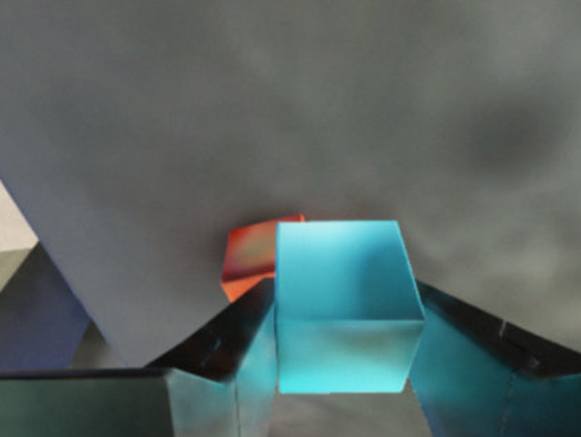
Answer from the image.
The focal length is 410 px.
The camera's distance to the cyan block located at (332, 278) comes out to 8.8 centimetres.
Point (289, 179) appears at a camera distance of 15.0 centimetres.
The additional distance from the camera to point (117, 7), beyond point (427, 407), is 2.9 centimetres.
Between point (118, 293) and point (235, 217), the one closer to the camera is point (235, 217).
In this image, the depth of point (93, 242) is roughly 16.9 centimetres.
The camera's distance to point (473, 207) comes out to 15.8 centimetres.
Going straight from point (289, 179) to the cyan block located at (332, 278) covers 6.8 centimetres.
